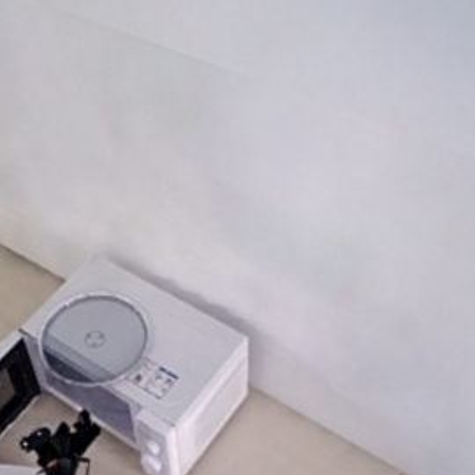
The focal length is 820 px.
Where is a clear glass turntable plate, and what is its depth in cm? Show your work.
Position in the image: (99, 335)
Edges: (38, 338), (149, 338)
Size in pixels = 149 - 38 = 111 px
Actual size ~ 24.3 cm
Depth = focal length * actual size / size in pixels = 820 * 24.3 / 111 = 179.5 cm
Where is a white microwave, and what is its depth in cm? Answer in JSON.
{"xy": [203, 382], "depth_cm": 168.4}
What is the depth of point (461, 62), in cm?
105.1
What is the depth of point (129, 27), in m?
1.410
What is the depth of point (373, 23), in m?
1.096
